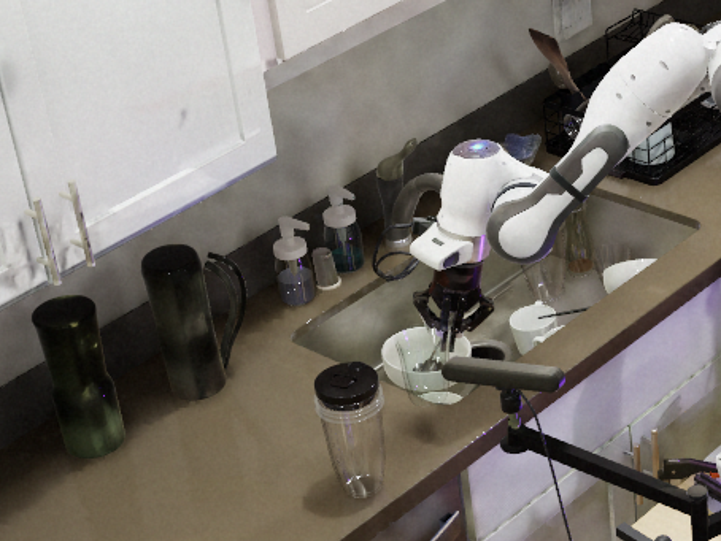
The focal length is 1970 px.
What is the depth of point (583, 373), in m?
3.330
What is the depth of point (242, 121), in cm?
297.9
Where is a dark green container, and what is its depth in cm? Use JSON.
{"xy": [73, 360], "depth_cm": 308.3}
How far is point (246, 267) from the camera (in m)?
3.544
